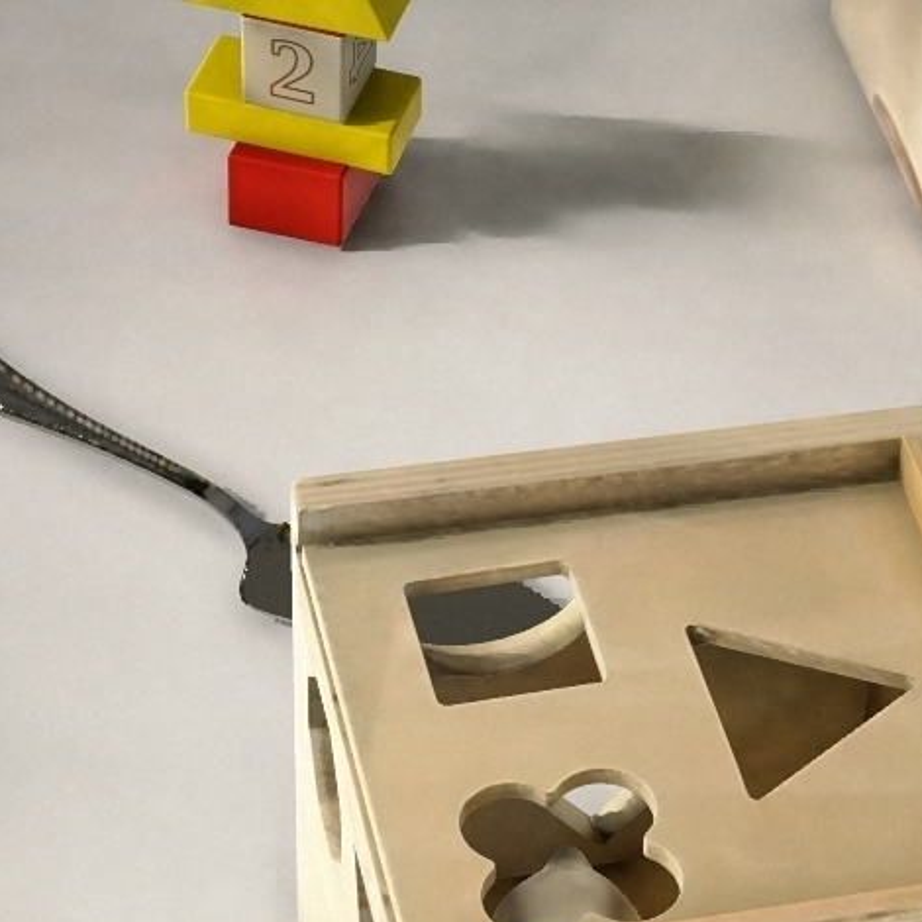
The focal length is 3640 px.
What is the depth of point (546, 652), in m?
0.798
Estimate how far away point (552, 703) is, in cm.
72.9
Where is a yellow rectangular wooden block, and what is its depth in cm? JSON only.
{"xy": [383, 91], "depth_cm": 101.3}
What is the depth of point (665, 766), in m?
0.719
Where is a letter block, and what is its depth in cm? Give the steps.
Pixel: (293, 51)
Edge pixels: (241, 58), (364, 83)
Span in pixels = sqrt((364 - 241)^2 + (83 - 58)^2) = 126 px
Real span ≈ 3.5 cm
Distance from the camera = focal length * real span / span in pixels = 3640 * 3.5 / 126 = 101.1 cm
